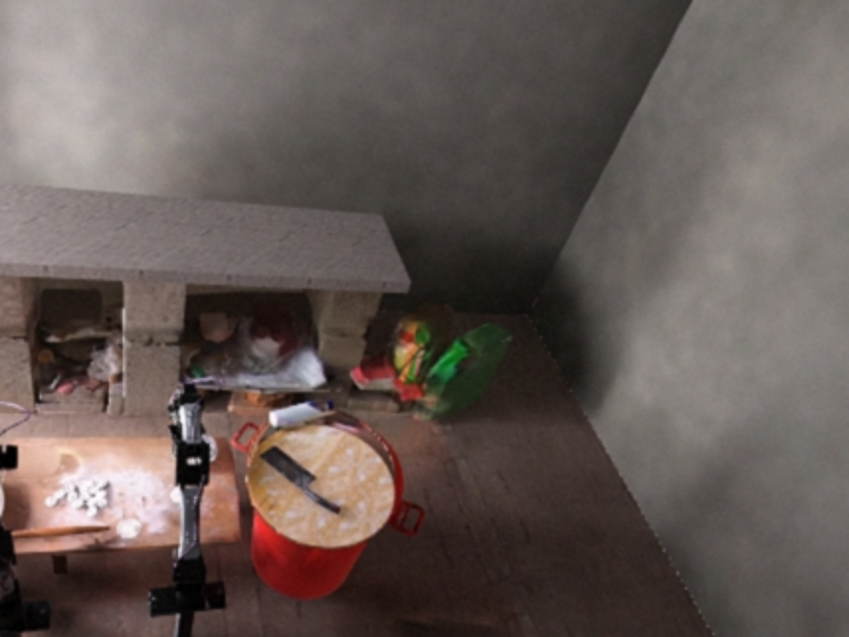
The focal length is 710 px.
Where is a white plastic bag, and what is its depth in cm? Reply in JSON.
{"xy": [287, 366], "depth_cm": 285.2}
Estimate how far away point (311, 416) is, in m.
2.294
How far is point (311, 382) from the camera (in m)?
2.859
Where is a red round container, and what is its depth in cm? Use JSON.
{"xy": [357, 428], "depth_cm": 234.1}
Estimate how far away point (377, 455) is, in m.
2.254
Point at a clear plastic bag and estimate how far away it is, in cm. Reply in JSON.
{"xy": [246, 337], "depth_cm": 275.7}
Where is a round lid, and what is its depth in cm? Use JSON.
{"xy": [297, 519], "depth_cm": 201.3}
